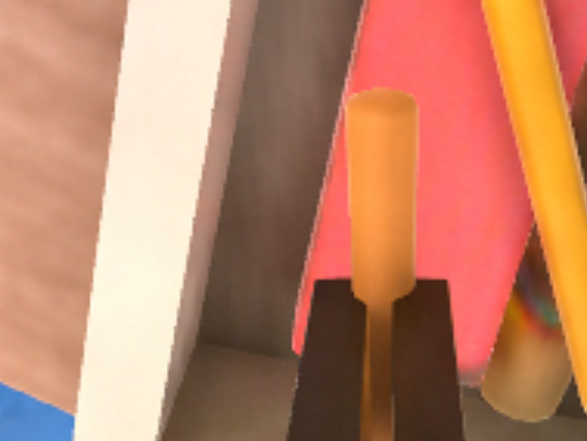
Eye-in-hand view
For pixel <333, 392> versus pixel <582, 312>, closer to the camera is pixel <333, 392>.
The distance separating pixel <582, 312> and pixel <563, 60> is roughly 40 mm.
Of pixel <107, 23> and pixel <423, 414>, the lower depth value goes to pixel <423, 414>.
Taking depth into account, pixel <423, 414> and pixel <333, 392> are 10 mm apart.
